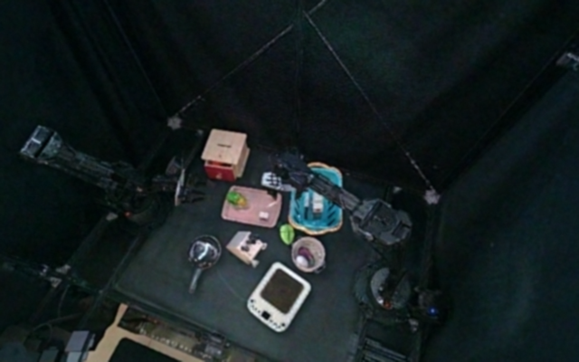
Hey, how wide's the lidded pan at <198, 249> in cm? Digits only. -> 11.8
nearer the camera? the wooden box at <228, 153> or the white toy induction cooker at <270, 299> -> white toy induction cooker
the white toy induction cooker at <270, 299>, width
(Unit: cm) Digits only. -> 14.9
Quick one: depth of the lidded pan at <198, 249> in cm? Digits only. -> 103.0
